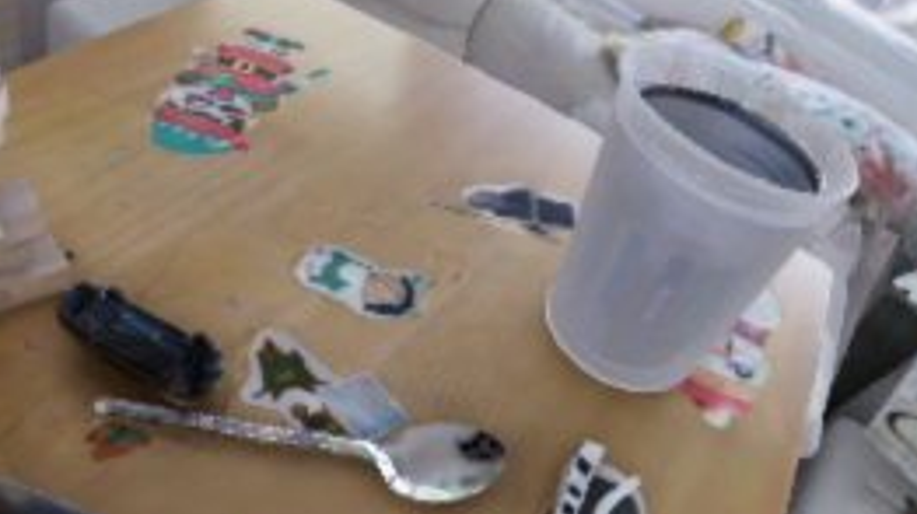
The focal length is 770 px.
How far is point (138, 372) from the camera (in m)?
0.287
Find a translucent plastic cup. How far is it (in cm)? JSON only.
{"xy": [684, 253], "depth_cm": 30.2}
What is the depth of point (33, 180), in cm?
36.4
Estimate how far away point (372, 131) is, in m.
0.479
